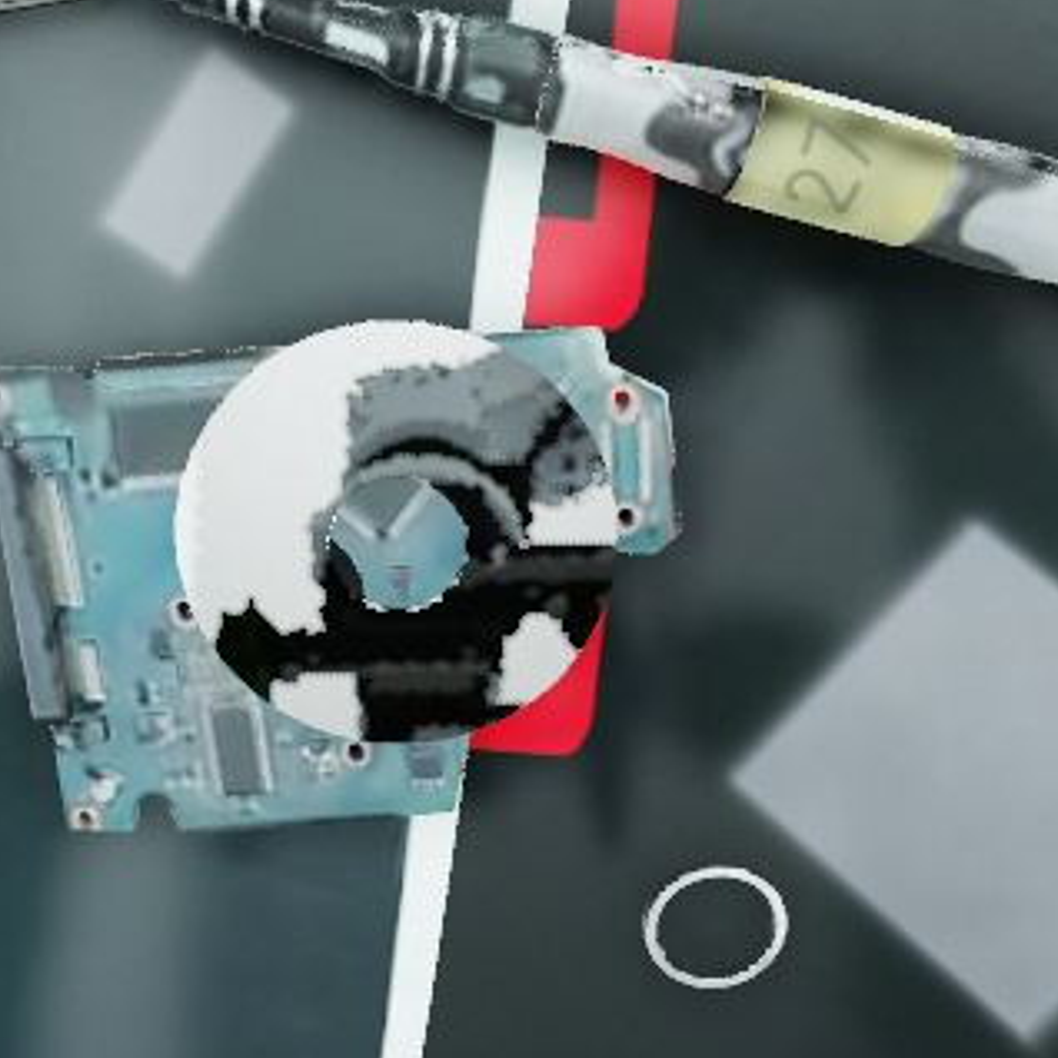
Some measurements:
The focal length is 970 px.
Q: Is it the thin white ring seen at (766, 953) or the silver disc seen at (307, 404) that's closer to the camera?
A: The silver disc
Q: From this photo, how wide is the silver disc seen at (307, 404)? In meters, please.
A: Around 0.064 m
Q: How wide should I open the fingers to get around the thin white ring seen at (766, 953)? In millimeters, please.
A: Around 24 mm
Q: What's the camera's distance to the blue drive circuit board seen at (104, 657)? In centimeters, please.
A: Around 14.7 cm
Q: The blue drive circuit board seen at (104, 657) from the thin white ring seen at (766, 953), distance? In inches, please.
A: Around 4.7 in
